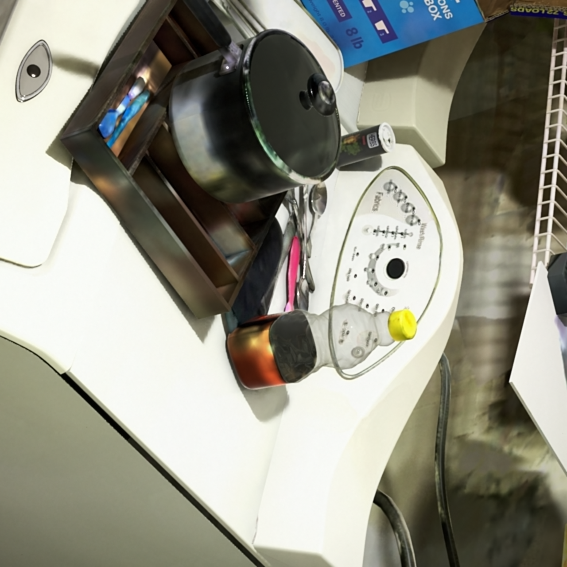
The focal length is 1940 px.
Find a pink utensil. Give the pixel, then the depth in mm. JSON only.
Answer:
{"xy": [295, 242], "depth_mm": 2565}

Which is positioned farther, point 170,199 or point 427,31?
point 427,31

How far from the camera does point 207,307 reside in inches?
91.16

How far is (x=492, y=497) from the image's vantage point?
9.227ft

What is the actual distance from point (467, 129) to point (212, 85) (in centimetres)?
105.7

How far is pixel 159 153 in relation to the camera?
7.609ft

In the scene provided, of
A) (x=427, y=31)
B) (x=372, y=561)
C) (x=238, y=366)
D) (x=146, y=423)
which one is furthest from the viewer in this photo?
(x=372, y=561)

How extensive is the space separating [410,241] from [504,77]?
71.5cm

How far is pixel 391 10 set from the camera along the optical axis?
2683 millimetres

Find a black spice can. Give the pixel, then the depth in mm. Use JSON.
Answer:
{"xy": [368, 146], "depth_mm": 2662}

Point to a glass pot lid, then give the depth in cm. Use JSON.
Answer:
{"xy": [275, 96], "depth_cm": 224.3}

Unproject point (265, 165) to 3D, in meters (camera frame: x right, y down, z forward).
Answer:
(-0.021, -0.136, 2.248)

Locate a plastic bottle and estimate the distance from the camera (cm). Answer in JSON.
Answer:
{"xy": [295, 356], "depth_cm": 234.8}

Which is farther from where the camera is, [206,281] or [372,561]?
[372,561]

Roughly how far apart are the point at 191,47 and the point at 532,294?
1.734 ft

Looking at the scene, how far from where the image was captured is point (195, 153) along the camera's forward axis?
7.458ft

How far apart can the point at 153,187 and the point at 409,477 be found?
833 millimetres

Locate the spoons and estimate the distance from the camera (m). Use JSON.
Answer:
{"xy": [301, 290], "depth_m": 2.566}

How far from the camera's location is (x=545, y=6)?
8.532 feet

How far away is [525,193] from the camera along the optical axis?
3.088 m

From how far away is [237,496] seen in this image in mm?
2357

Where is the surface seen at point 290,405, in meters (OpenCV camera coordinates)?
(0.009, 0.156, 2.486)

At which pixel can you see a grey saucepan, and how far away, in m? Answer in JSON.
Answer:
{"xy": [199, 86], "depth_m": 2.267}
